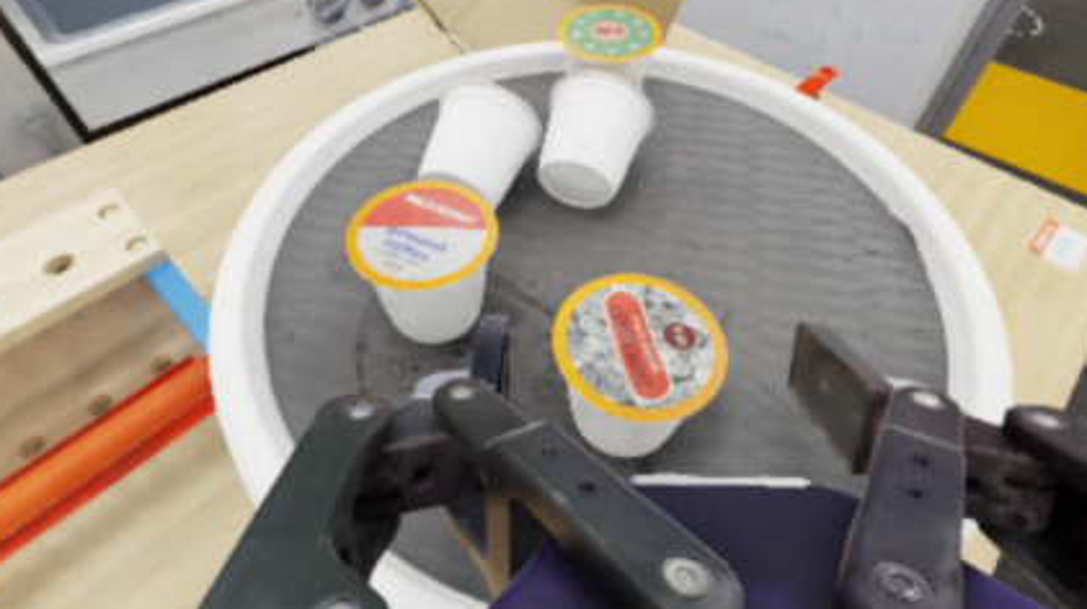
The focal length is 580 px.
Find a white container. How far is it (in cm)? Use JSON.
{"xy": [626, 398], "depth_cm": 15.8}
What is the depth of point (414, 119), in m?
0.304
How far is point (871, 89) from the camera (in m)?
1.105
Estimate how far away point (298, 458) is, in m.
0.094
